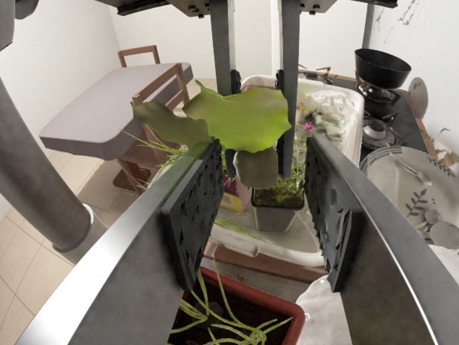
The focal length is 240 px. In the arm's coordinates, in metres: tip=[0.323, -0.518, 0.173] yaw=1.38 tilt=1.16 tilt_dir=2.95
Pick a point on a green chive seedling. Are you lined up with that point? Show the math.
Green chive seedling: at (248, 335)
Going straight down, the gripper lands at: (263, 295)
Error right in the image ≈ -0.014 m
Error up in the image ≈ -0.042 m
Image right, in the arm's axes = (cos(yaw), sin(yaw)) = (cos(1.38), sin(1.38)) = (0.190, 0.982)
Image up, in the arm's axes = (-sin(yaw), cos(yaw)) = (-0.982, 0.190)
Move = error right × image right + error up × image up = -0.014 × (0.190, 0.982) + (-0.042) × (-0.982, 0.190) = (0.039, -0.022) m
New position = tip + move = (0.323, -0.518) + (0.039, -0.022) = (0.362, -0.540) m
Length of the move = √(0.039² + (-0.022)²) = 0.045 m
Lined up (within 0.02 m)? 0.045 ≥ 0.02, so no
